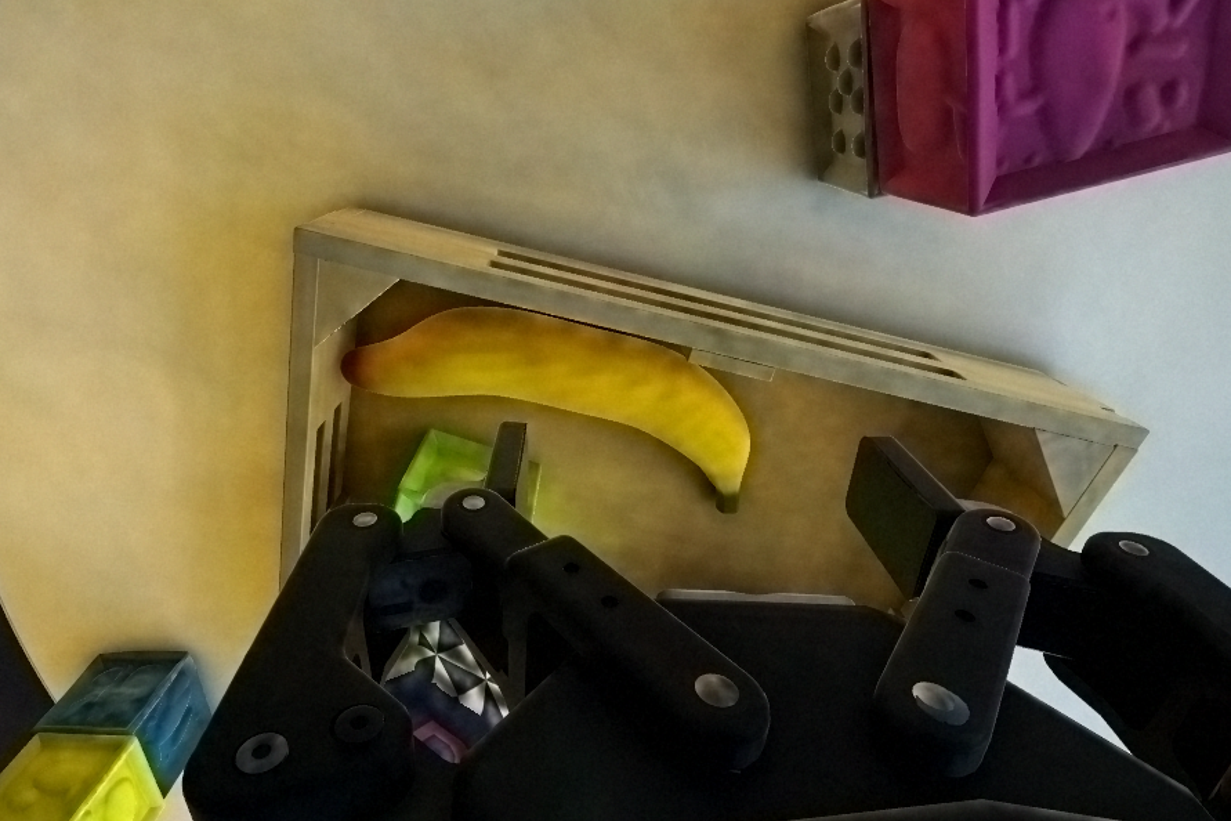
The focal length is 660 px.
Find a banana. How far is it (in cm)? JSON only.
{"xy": [528, 358], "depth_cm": 24.6}
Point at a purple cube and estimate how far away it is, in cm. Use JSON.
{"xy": [971, 85], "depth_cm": 14.0}
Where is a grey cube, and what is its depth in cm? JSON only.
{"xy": [842, 61], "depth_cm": 21.1}
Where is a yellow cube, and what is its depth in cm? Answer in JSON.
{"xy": [46, 795], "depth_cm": 30.8}
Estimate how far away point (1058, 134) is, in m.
0.145
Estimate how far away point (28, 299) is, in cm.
28.9
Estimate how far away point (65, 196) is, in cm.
26.8
